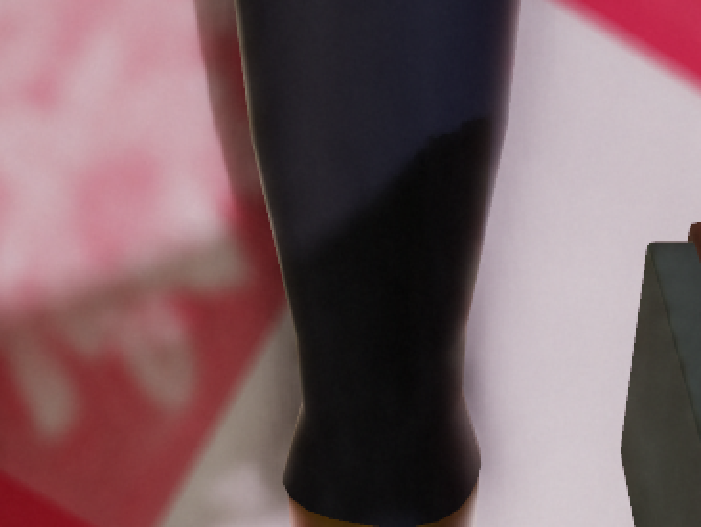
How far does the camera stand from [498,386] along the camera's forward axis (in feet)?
0.57

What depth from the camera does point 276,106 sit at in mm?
138

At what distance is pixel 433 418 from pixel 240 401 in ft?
0.12

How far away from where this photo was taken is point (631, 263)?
0.531ft

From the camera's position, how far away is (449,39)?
0.13 meters

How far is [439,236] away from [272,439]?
5.4 centimetres

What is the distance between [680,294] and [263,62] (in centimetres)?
6.0

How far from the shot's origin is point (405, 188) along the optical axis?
138 millimetres

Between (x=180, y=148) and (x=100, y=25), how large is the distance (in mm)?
17

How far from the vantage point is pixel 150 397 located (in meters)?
0.19

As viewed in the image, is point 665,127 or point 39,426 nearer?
point 665,127

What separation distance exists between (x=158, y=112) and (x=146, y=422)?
0.04 meters

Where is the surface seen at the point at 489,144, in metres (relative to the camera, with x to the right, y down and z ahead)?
(0.014, -0.012, 0.142)

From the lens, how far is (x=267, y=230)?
6.82 inches

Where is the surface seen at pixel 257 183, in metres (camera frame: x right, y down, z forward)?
(-0.011, -0.010, 0.171)

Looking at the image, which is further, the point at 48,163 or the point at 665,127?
the point at 48,163

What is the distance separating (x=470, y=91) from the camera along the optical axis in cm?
13.5

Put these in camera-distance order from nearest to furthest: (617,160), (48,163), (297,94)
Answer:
(297,94), (617,160), (48,163)

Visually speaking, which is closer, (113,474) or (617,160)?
(617,160)

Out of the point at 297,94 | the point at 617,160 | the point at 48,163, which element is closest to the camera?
the point at 297,94

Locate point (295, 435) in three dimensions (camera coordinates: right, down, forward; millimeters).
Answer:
(-6, 20, 165)

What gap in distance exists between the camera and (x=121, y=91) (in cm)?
17.1

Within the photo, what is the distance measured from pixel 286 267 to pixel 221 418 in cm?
4.2
